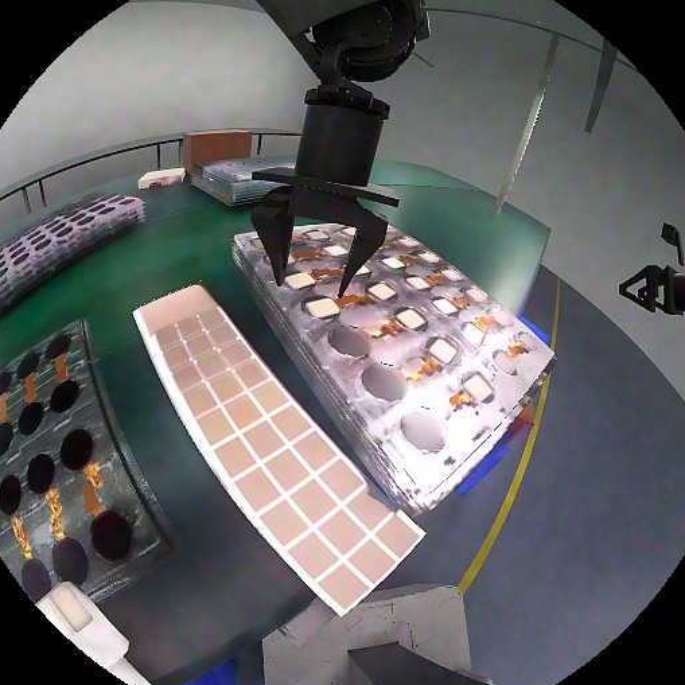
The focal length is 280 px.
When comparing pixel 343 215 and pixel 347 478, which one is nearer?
pixel 343 215

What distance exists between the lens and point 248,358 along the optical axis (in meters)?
0.268

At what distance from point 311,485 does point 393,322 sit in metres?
0.185

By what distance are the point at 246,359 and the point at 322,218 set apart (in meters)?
0.158

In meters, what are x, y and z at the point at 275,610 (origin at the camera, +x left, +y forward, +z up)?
(0.048, 0.128, -0.190)

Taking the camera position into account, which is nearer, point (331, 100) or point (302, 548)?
point (331, 100)

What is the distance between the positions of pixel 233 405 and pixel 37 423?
9.14 inches

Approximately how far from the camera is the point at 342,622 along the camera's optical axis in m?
0.397

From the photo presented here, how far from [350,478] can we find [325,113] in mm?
265

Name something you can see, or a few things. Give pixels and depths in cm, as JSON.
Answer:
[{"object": "dark grey tray", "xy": [140, 505], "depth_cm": 14.9}]

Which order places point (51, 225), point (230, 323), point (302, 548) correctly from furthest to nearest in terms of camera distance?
point (51, 225) > point (230, 323) > point (302, 548)

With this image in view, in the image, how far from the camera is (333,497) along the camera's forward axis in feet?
0.623

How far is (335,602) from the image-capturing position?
0.131 m

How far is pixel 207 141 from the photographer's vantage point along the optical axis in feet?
2.439

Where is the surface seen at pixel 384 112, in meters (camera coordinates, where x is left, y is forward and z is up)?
(-0.029, 0.144, 0.158)

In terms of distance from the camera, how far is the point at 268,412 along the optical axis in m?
0.232

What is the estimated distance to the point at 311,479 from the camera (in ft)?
0.647

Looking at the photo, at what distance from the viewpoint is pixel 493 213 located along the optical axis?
115.9 cm
